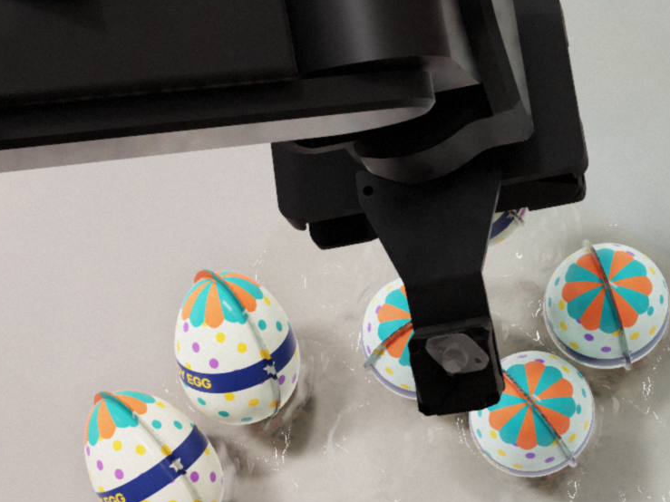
how far is it the toy egg near (239, 345) to the surface at (577, 419)
Answer in a sentence.
The actual distance between the toy egg near (239, 345) and the surface at (577, 419) is close to 134 millimeters.
What's the z-distance of the toy egg near (239, 345) from the camera? Answer in a sentence.
Seen from the camera, the toy egg near (239, 345) lies at a depth of 800 millimeters.
Camera distance of the surface at (81, 491)? Answer in a sentence.
The distance from the camera to the surface at (81, 491) is 865 millimeters.
